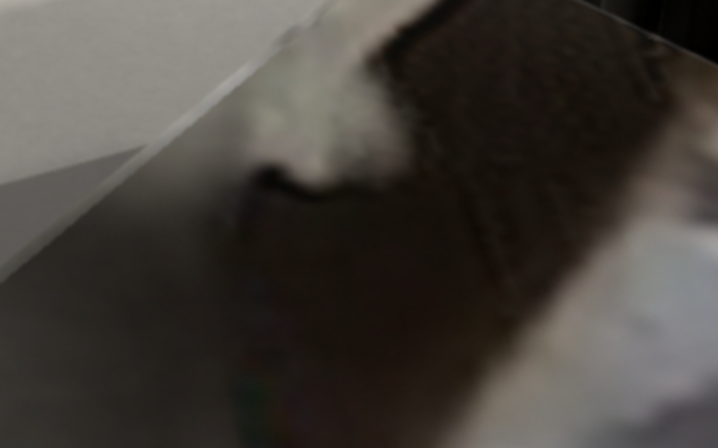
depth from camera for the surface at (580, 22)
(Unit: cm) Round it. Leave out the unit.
36
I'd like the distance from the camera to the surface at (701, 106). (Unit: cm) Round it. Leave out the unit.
35
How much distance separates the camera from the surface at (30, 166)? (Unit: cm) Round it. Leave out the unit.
95
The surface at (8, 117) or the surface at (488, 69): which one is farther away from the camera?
surface at (8, 117)
